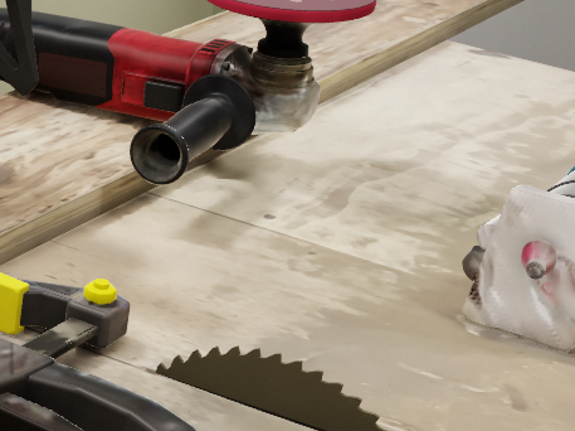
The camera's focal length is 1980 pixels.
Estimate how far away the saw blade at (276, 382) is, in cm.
101.0
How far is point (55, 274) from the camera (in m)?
1.120
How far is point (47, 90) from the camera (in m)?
1.352
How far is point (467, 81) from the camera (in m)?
1.606
